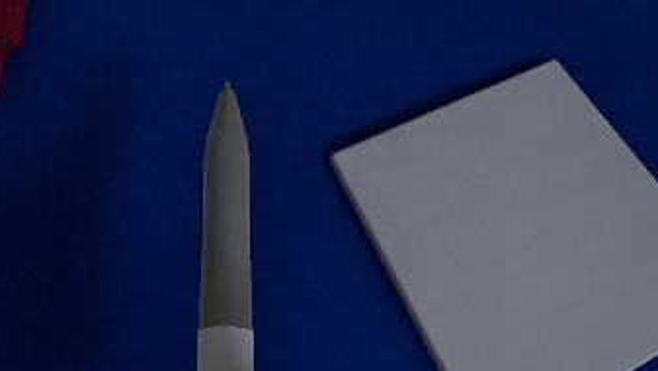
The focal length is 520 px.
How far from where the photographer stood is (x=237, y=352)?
88 mm

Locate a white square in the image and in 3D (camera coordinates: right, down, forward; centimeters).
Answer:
(506, 299), at (4.2, 2.9, 13.7)

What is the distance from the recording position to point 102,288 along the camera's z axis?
121 mm

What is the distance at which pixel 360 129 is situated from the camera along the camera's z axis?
0.152 meters

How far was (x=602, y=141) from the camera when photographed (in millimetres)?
161

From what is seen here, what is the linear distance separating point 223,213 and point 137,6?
89mm

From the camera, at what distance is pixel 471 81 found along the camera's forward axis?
16.6 centimetres

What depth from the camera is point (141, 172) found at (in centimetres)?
13.4

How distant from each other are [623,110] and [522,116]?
34mm

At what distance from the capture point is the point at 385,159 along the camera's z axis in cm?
14.6

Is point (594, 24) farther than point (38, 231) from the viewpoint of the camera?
Yes

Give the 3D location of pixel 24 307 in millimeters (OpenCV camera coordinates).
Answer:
(-74, 30, 115)

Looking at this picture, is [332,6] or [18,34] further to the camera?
[332,6]

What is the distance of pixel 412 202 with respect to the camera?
0.142 m

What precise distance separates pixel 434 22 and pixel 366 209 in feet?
0.223

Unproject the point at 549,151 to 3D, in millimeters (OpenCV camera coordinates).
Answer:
(58, -8, 156)
